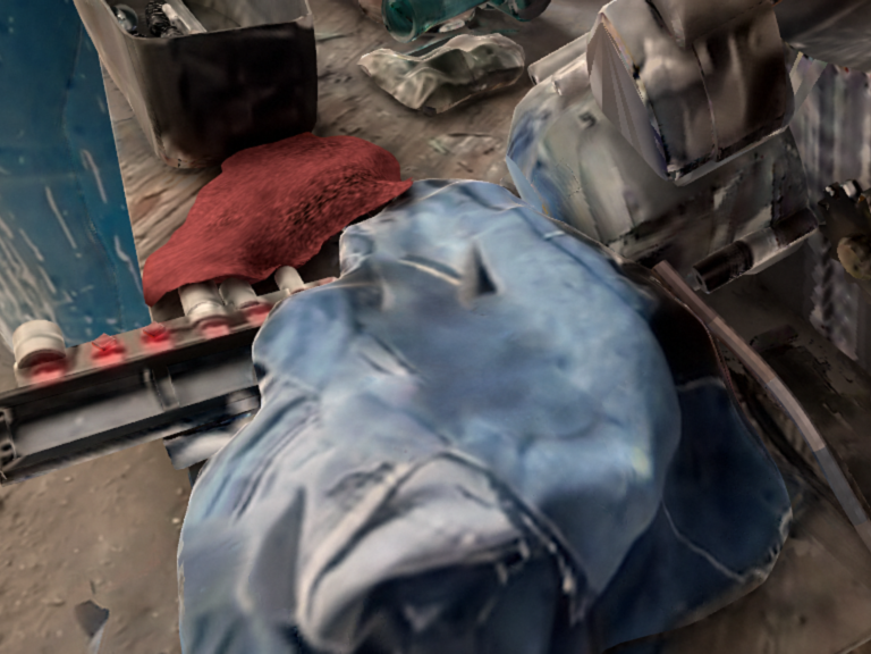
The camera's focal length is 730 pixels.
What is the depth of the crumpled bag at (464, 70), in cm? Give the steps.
Real size ≈ 12.3 cm
Edges: (379, 86), (523, 60)
Size in pixels = sqrt((523 - 379)^2 + (86 - 60)^2) = 146 px
Depth = focal length * real size / size in pixels = 730 * 12.3 / 146 = 61.5 cm
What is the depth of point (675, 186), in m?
0.336
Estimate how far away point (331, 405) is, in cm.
26.9
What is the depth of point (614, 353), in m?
0.294
